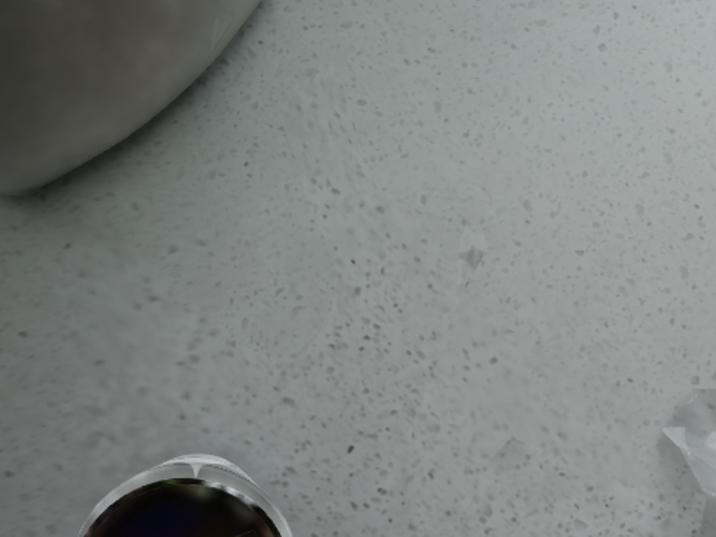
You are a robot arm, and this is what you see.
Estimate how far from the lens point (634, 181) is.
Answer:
Approx. 0.381m.
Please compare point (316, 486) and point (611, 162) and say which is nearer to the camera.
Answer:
Point (316, 486).
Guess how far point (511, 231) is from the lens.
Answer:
Approx. 0.360m.
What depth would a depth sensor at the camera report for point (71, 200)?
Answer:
Approx. 0.313m.
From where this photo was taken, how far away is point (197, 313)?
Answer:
Approx. 0.314m.
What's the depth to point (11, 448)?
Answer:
Approx. 0.278m.
